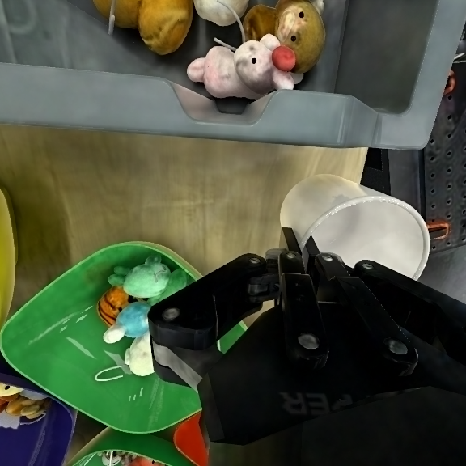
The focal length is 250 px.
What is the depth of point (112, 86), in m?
0.082
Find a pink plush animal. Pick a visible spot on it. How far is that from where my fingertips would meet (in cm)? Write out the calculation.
Where the fingertips would meet: pixel (293, 241), depth ≈ 17.2 cm
Pink plush animal: pixel (230, 73), depth ≈ 19.2 cm
Forward = object depth - fingertip depth = 19.2 - 17.2 = 2.0 cm
Right of the fingertips ≈ -4.4 cm
Down from the fingertips ≈ -12.7 cm
Total distance = sqrt(forward^2 + right^2 + down^2) = sqrt(2.0^2 + (-4.4)^2 + (-12.7)^2) = 13.6 cm
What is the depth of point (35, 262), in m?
0.286
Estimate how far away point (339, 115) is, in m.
0.091
